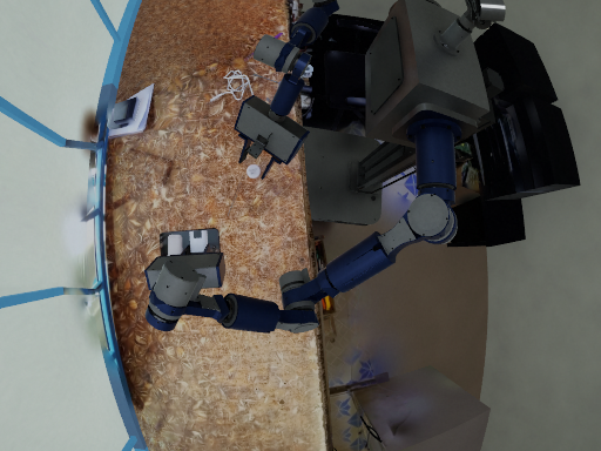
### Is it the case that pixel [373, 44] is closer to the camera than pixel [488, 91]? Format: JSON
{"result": false}

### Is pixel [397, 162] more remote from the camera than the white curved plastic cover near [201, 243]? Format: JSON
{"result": true}

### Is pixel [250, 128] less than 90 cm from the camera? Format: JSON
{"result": true}

